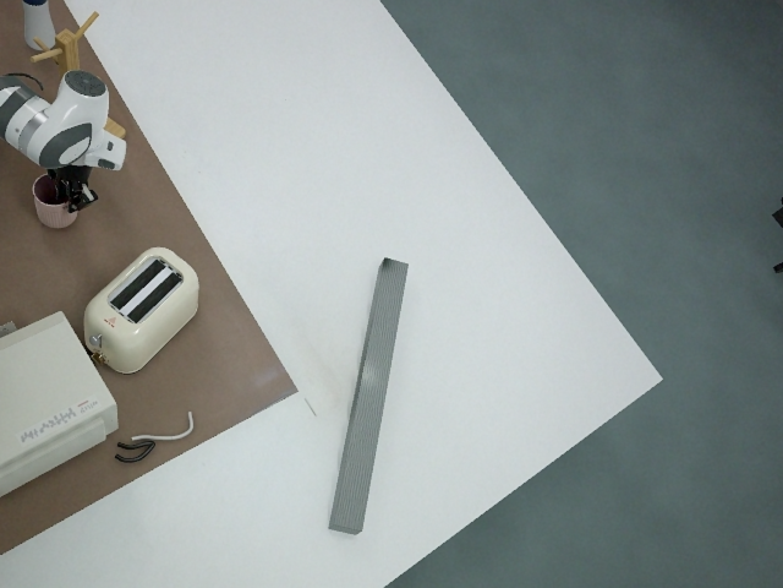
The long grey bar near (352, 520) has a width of 0.07 m.
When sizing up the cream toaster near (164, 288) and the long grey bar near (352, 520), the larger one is the long grey bar.
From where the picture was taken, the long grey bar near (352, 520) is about 1.60 m away.
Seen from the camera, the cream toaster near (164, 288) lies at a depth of 1.63 m.
